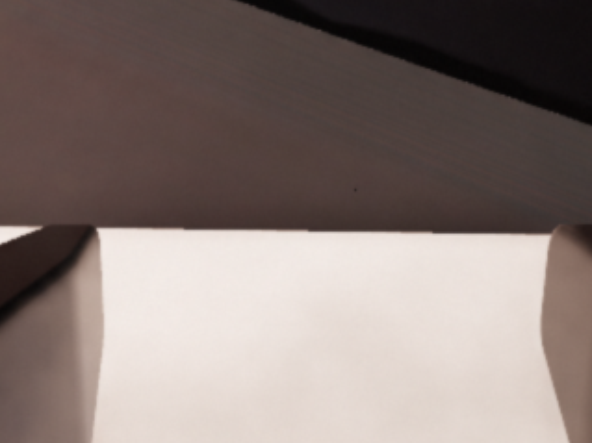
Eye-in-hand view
1. How far away from the viewer does pixel x=370, y=228 sit in millimetres? Digits only.
165
2. Range to pixel x=496, y=364 in millimetres? Digits only.
148
3. I'm trying to figure out if pixel x=180, y=353 or pixel x=232, y=12 is closer to the camera. Which?
pixel x=180, y=353
